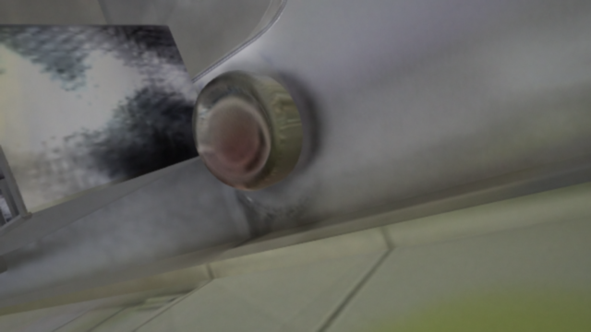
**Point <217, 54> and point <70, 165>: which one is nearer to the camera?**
Point <70, 165>.

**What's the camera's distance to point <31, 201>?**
14.7 cm.

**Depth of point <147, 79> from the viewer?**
20.1 cm.

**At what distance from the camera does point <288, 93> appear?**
18.4 cm.

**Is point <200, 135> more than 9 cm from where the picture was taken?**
Yep.

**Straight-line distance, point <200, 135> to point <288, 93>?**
5.3 cm.

